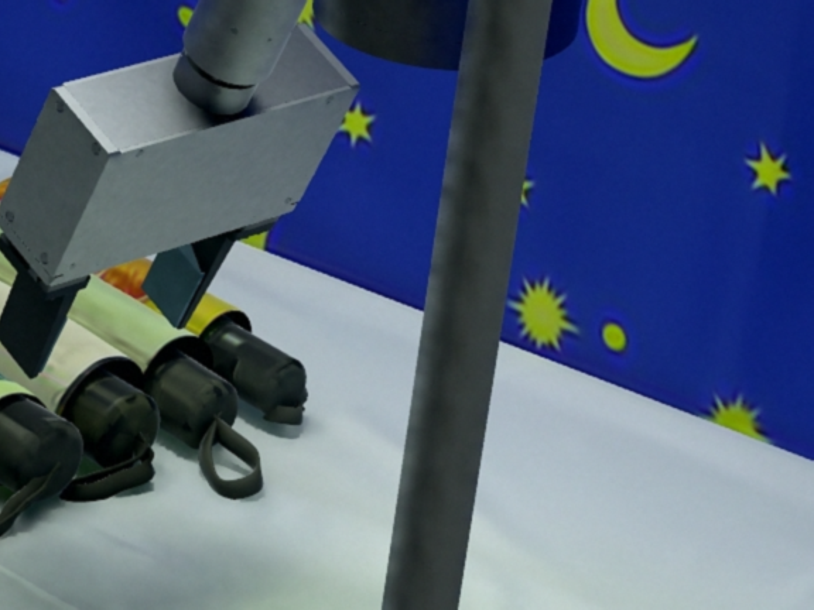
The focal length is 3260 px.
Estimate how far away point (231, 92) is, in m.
1.414
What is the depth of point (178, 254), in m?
1.544
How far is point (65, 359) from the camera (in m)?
1.654
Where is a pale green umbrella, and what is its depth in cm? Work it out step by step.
Pixel: (201, 393)
Opposite edges: (182, 443), (238, 396)
Size in the image = √((238 − 182)² + (443 − 396)²) = 73 px
Physical size ≈ 3.9 cm
Distance = focal length × physical size ÷ size in the image = 3260 × 3.9 ÷ 73 = 174.2 cm
